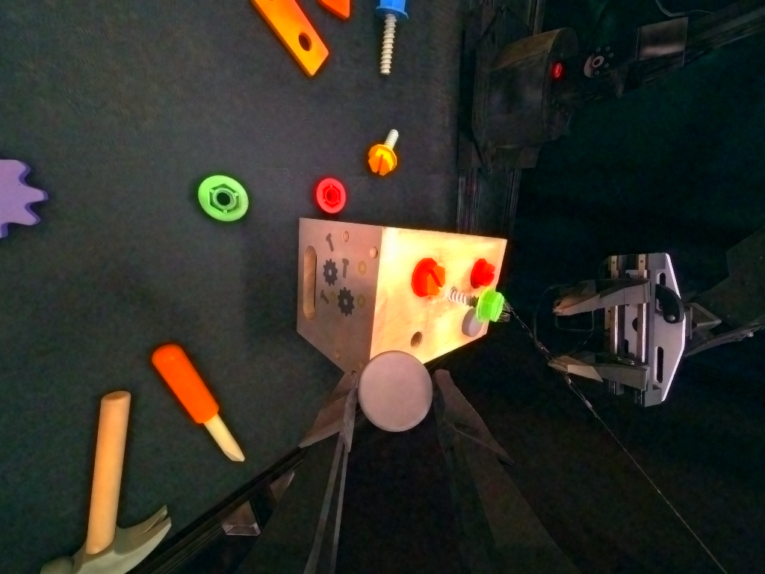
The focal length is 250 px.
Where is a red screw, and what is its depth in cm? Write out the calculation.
Pixel: (424, 281)
Opposite edges: (428, 258), (428, 295)
Size in pixels = 295 − 258 = 37 px
Real size ≈ 3.1 cm
Distance from the camera = focal length × real size / size in pixels = 250 × 3.1 / 37 = 20.9 cm
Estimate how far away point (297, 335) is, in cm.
28.9
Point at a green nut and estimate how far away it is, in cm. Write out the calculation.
Pixel: (225, 214)
Opposite edges: (207, 213), (238, 183)
Size in pixels = √((238 − 207)² + (213 − 183)²) = 43 px
Real size ≈ 3.4 cm
Distance from the camera = focal length × real size / size in pixels = 250 × 3.4 / 43 = 19.8 cm
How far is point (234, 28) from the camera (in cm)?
18.7
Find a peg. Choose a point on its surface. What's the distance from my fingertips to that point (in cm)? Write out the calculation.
Where the fingertips would meet: at (393, 373), depth ≈ 11.6 cm
Peg: at (389, 396), depth ≈ 10.4 cm
Ahead = object depth − fingertip depth = 10.4 − 11.6 = -1.2 cm
Right of the fingertips ≈ -0.2 cm
Down from the fingertips ≈ 0.6 cm
Total distance = √(ahead² + right² + down²) = √((-1.2)² + (-0.2)² + 0.6²) = 1.4 cm
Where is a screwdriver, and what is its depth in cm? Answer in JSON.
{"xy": [184, 377], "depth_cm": 20.6}
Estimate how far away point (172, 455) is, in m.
0.232
